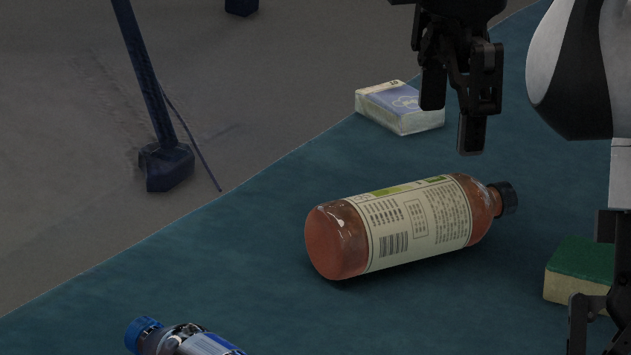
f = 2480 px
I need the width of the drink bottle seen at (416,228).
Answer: 0.2 ft
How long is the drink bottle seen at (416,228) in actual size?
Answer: 0.6 ft
